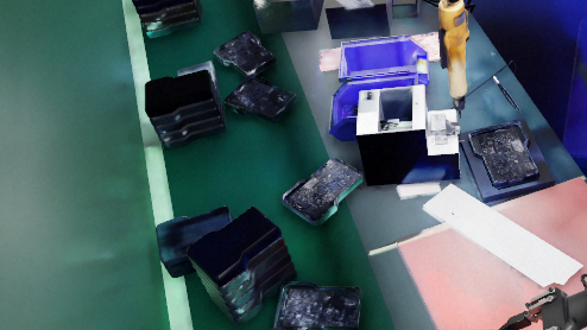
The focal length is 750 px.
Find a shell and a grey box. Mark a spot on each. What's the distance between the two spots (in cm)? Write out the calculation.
Shell: pixel (171, 89), depth ≈ 156.8 cm
Grey box: pixel (361, 16), depth ≈ 170.8 cm
Gap in the image plane ≈ 45.1 cm
Depth gap = 170.8 − 156.8 = 14.0 cm
Total distance = √(gap in the image plane² + depth gap²) = √(45.1² + 14.0²) = 47.2 cm
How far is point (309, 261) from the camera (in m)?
1.37
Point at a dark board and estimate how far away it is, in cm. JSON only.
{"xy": [239, 52], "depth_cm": 177.3}
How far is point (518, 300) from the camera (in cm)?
123.9
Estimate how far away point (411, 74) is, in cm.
153.4
